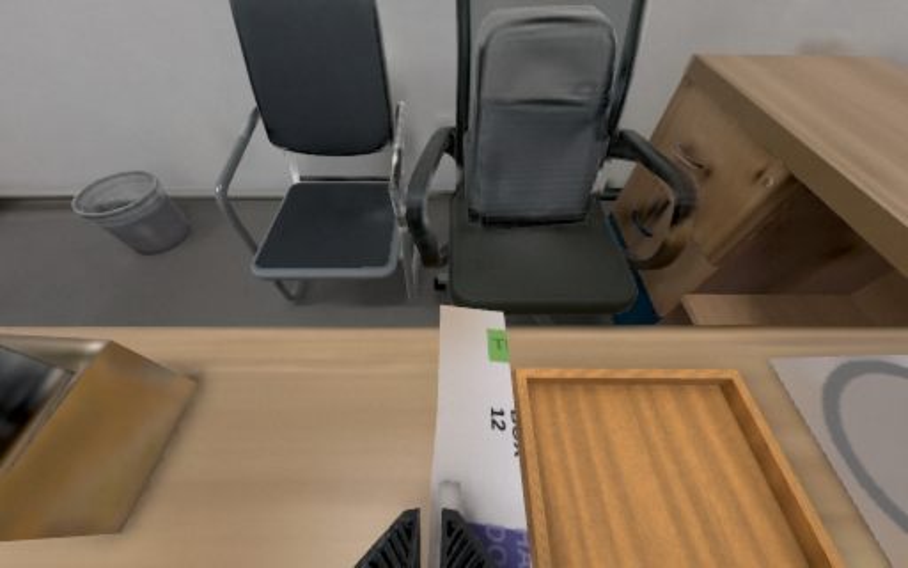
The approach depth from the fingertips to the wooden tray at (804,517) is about 8.4 centimeters.
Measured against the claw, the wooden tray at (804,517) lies right.
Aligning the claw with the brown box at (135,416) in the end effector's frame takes 22.7 centimeters left and 3.7 centimeters down.
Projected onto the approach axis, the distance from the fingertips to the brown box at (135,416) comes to 11.3 centimeters.
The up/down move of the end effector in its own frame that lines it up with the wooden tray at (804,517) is 9.2 centimeters down.
